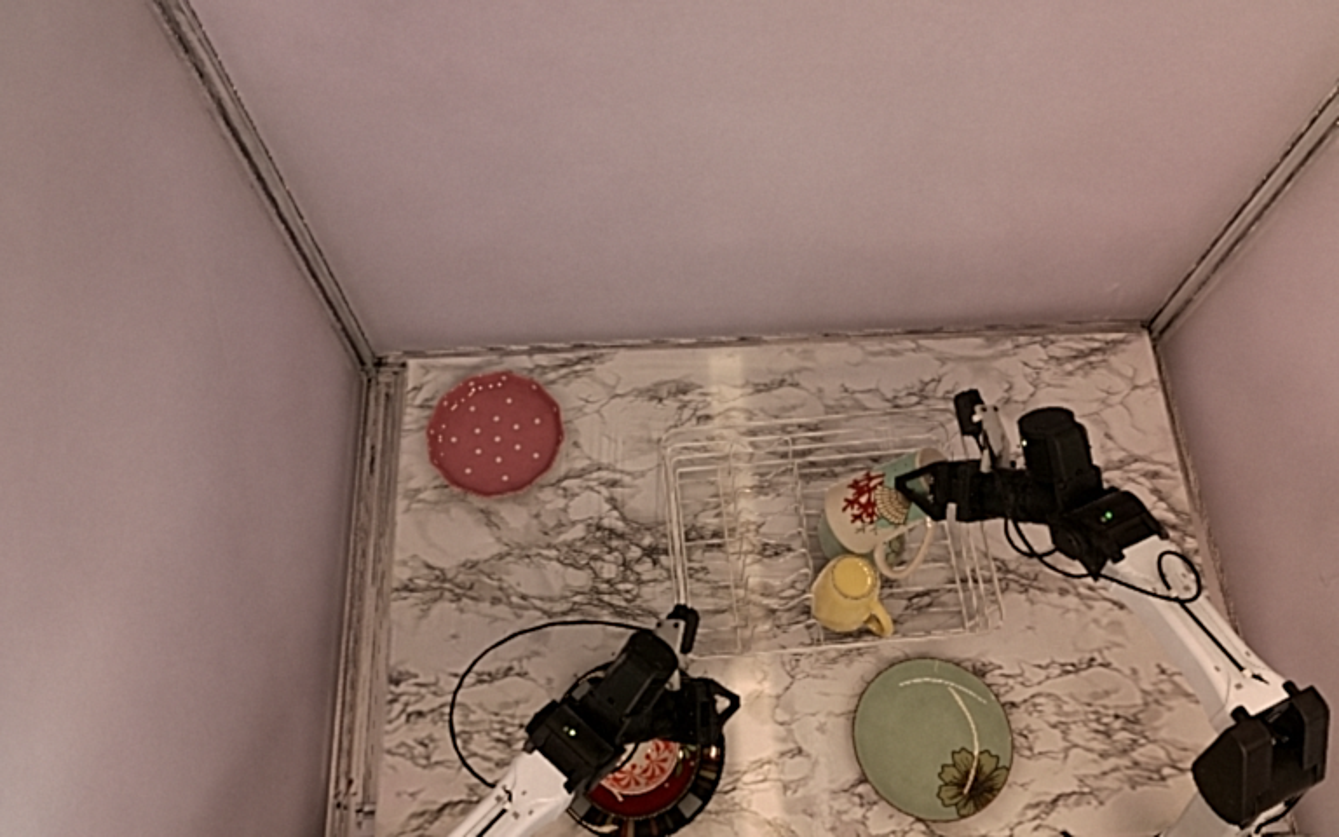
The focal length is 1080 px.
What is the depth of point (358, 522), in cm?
154.8
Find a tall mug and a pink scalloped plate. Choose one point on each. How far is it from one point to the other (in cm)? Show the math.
Tall mug: at (858, 527), depth: about 128.7 cm
Pink scalloped plate: at (490, 412), depth: about 156.8 cm
Offset across the image: about 50.4 cm
Depth offset = 156.8 - 128.7 = 28.1 cm
Total distance = sqrt(offset across the image^2 + depth offset^2) = sqrt(50.4^2 + 28.1^2) = 57.7 cm
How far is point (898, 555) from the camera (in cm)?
143.0
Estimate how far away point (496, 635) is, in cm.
143.5
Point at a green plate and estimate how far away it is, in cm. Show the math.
Pixel: (919, 728)
Opposite edges: (932, 657), (932, 822)
Size in the image = 822 - 657 = 165 px
Actual size: about 20.0 cm
Distance = focal length * actual size / size in the image = 1080 * 20.0 / 165 = 130.9 cm
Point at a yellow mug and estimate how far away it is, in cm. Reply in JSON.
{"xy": [858, 593], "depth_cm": 132.2}
